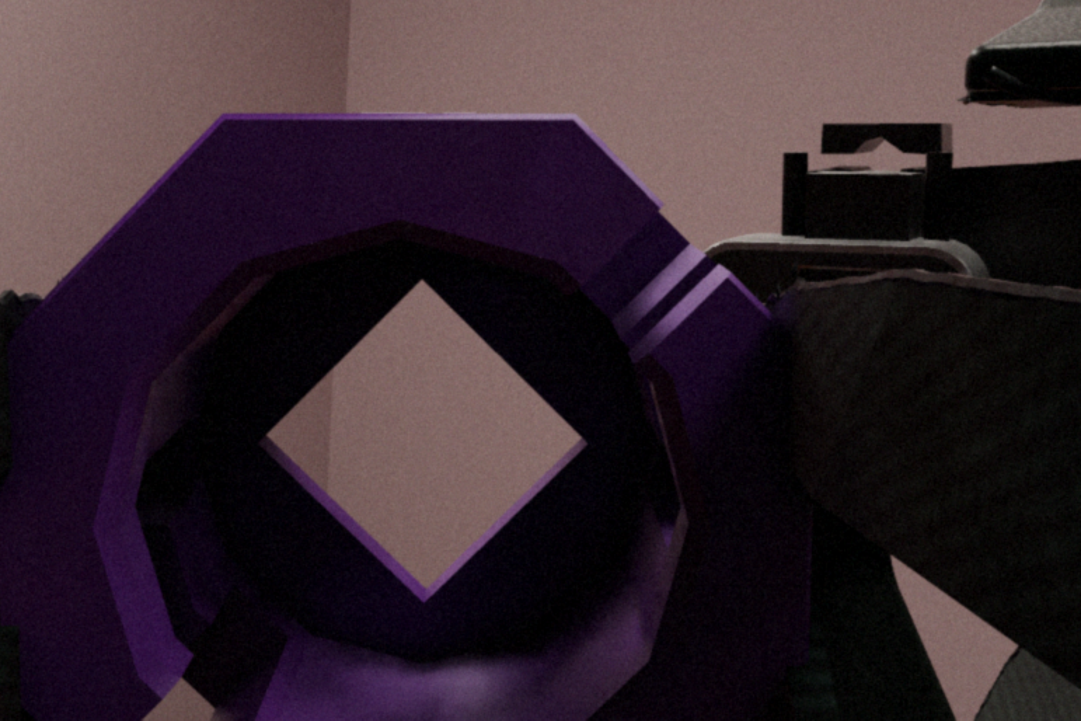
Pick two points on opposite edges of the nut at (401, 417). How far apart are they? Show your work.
Actual span ≈ 3.9 cm
Edges: (9, 417), (790, 417)
Span in pixels = 790 - 9 = 781 px
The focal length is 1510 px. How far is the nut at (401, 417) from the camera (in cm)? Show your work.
Depth = focal length · actual span / span in pixels = 1510 · 3.9 / 781 = 7.5 cm
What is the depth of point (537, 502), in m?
0.097
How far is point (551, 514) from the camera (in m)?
0.097
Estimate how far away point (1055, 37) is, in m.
0.120
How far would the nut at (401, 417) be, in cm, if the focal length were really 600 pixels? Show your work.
Depth = focal length · actual span / span in pixels = 600 · 3.9 / 781 = 3.0 cm
